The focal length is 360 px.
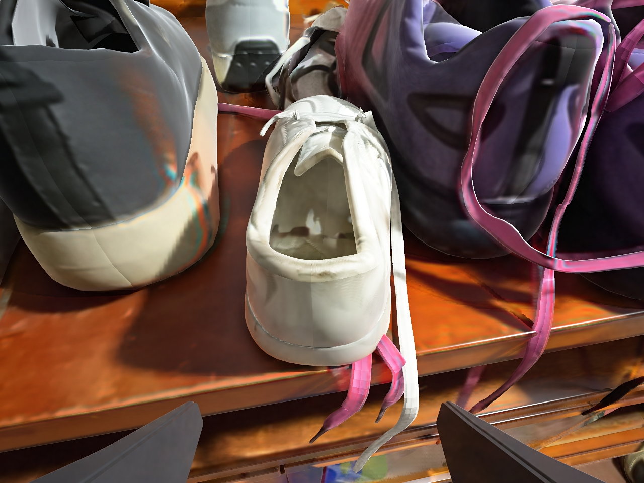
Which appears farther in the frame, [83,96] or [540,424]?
[540,424]

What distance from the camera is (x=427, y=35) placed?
0.22m

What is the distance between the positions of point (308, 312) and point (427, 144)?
11.2 centimetres

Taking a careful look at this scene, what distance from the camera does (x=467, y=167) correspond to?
0.15 metres

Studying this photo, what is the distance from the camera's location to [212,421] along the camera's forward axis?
0.909 ft

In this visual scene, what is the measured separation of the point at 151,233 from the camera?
0.17 meters

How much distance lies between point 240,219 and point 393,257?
0.308 ft

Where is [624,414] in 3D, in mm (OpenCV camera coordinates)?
(577, 331, 693)

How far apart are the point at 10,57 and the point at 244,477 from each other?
289 mm

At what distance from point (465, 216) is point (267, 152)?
0.10 m

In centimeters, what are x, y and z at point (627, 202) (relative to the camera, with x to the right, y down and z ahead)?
(13.3, -1.7, 15.9)

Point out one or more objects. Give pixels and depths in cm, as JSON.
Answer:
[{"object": "white sneaker", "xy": [334, 249], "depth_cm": 17.8}]

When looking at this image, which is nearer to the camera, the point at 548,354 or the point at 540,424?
the point at 548,354

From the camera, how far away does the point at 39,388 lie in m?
0.15

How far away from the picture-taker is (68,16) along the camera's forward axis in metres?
0.25

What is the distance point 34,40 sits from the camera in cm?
19.1

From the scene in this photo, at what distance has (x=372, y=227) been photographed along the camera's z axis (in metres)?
0.14

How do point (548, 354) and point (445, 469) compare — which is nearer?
point (548, 354)
